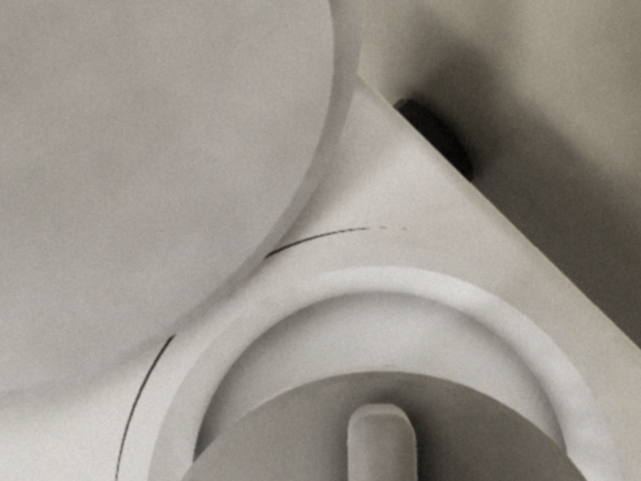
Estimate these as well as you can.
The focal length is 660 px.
Which is closer: the point at column 72, row 321, the point at column 417, row 20? Answer: The point at column 72, row 321
Work out how far the point at column 129, row 31 is from the camera's viewpoint. Answer: Roughly 8.8 centimetres
The point at column 236, row 194 is how far from the camera? Answer: Roughly 12.0 centimetres
